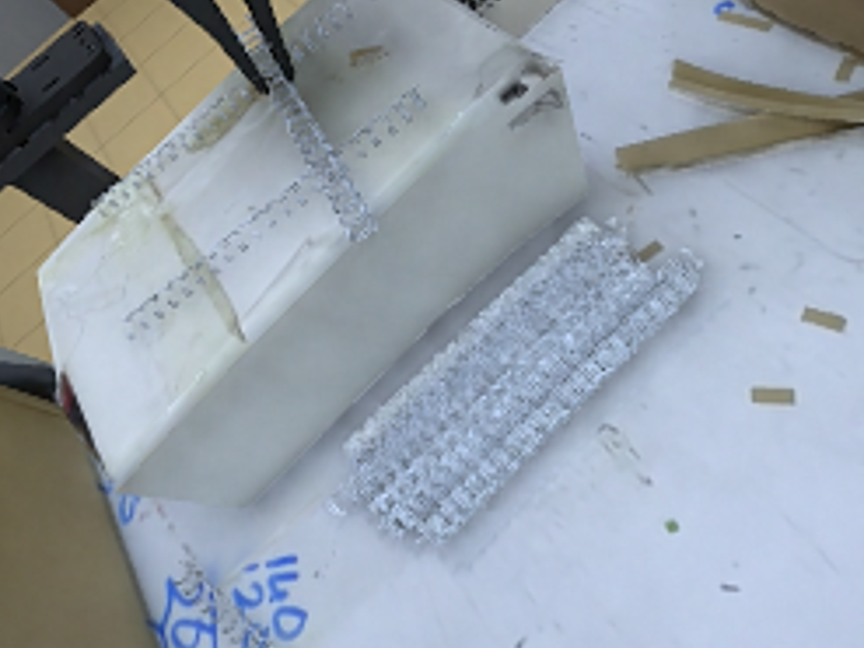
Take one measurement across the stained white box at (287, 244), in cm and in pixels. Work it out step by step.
Real size ≈ 26.3 cm
Endpoints: (80, 436), (513, 35)
Apparent size = √((513 - 80)² + (436 - 35)²) = 590 px
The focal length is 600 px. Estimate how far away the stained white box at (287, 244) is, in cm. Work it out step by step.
Depth = focal length × real size / apparent size = 600 × 26.3 / 590 = 26.7 cm
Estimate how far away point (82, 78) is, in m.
0.416
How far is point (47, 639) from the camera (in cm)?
26.3
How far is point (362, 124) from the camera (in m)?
0.279
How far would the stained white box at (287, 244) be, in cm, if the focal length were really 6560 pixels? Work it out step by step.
Depth = focal length × real size / apparent size = 6560 × 26.3 / 590 = 292.4 cm
